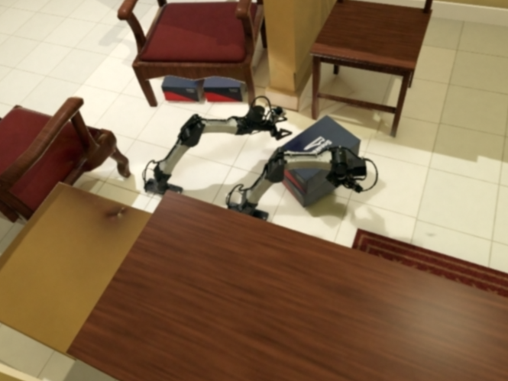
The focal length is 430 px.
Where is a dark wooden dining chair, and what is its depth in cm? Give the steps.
Location: (376, 45)
Endpoints: (336, 0), (429, 20)
Size in the image = √((429 - 336)² + (20 - 0)²) = 95 px
True size ≈ 45.4 cm
Depth = focal length × true size / size in the image = 430 × 45.4 / 95 = 205.5 cm
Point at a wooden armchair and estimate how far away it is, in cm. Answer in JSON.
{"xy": [22, 179], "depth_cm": 180.5}
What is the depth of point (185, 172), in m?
2.206
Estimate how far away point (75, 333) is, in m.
1.353
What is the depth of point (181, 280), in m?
0.979
